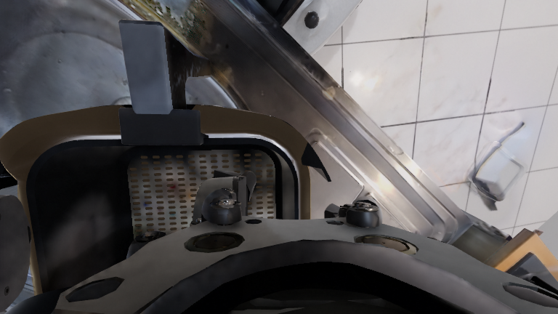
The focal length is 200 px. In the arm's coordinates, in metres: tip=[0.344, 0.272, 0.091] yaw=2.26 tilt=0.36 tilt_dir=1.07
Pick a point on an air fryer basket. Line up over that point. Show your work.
Air fryer basket: at (84, 214)
Where the gripper would land: (270, 162)
Error right in the image ~ -0.193 m
Error up in the image ~ -0.030 m
Image right, in the arm's axes = (cos(yaw), sin(yaw)) = (cos(2.26), sin(2.26)) = (-0.636, 0.772)
Image up, in the arm's axes = (-sin(yaw), cos(yaw)) = (-0.772, -0.636)
Move = error right * image right + error up * image up = -0.193 * (-0.636, 0.772) + (-0.030) * (-0.772, -0.636) = (0.146, -0.130) m
Target = tip + move = (0.344, 0.272) + (0.146, -0.130) = (0.490, 0.142) m
Length of the move = sqrt(0.146**2 + (-0.130)**2) = 0.195 m
Lined up before moving (within 0.02 m)? 0.195 >= 0.02, so no
